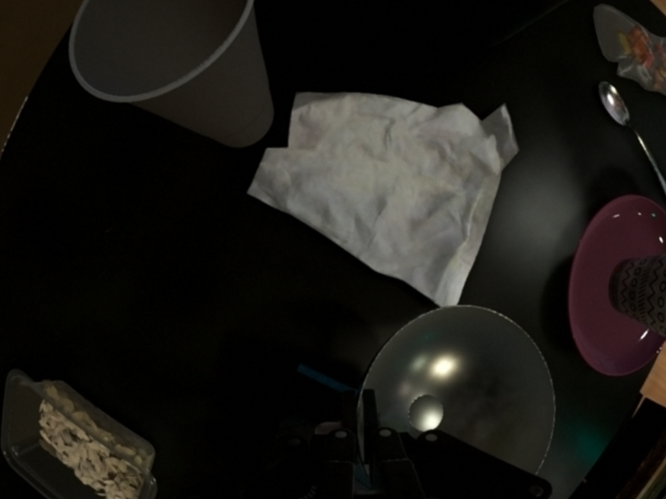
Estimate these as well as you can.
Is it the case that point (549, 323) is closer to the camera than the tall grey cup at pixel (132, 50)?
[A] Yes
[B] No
B
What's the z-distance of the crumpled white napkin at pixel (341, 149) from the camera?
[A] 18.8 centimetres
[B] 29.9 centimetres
B
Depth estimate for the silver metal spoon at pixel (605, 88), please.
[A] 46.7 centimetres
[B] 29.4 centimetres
B
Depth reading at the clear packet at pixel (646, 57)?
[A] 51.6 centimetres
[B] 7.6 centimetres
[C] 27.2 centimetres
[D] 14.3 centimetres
C
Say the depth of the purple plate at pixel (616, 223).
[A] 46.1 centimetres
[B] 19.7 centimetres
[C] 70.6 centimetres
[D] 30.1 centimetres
D
